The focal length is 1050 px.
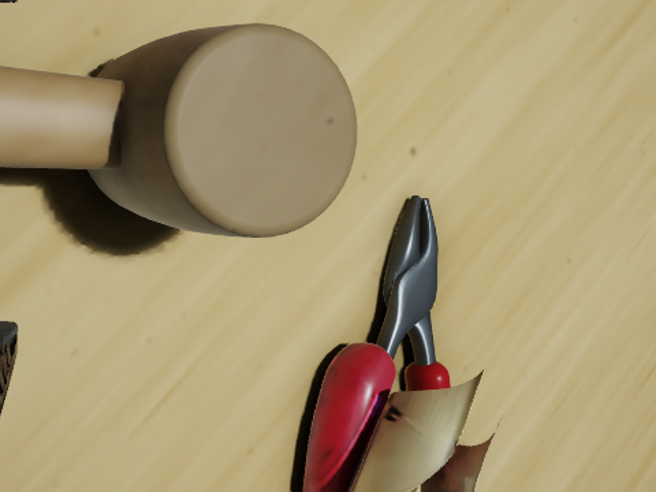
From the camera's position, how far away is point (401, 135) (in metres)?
0.40

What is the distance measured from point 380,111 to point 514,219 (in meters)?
0.08

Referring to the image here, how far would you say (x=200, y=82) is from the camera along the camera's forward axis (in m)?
0.26

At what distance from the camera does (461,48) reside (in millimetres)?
412

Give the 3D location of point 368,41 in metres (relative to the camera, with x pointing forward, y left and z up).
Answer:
(0.387, -0.015, 0.075)

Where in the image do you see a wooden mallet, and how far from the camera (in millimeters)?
(261, 149), 265 millimeters

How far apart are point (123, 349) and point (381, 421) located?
0.09 metres

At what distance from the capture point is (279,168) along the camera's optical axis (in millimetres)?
268

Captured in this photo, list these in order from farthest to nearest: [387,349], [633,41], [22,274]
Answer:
[633,41] → [387,349] → [22,274]

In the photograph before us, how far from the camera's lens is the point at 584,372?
46.5 centimetres

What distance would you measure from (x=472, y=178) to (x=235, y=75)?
0.590 ft

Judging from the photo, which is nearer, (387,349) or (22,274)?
(22,274)

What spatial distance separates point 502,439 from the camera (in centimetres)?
44.0

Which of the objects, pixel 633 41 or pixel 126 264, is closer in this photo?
pixel 126 264

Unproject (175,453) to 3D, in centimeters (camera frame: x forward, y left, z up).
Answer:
(35.4, 5.1, -7.0)

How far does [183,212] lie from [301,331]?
119 millimetres

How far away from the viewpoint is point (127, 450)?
0.34 meters

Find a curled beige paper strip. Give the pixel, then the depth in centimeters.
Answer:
(413,440), 34.8 centimeters

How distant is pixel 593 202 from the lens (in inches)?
18.15
